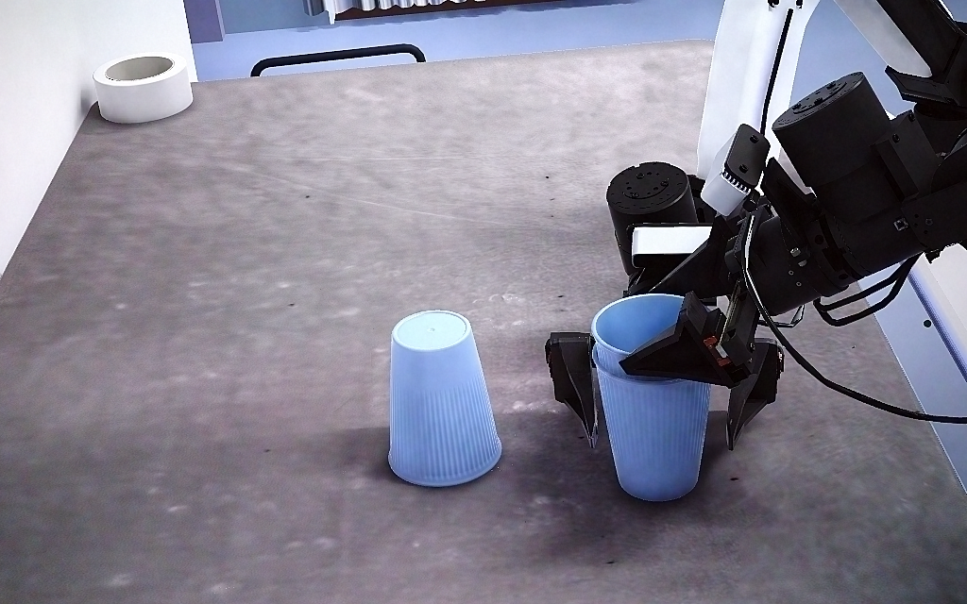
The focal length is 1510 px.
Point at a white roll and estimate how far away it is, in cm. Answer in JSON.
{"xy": [163, 75], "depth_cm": 173.2}
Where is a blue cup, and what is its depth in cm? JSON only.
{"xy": [435, 363], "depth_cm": 103.8}
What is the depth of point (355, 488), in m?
1.082
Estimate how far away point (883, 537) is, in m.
0.988
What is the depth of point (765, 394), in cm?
108.7
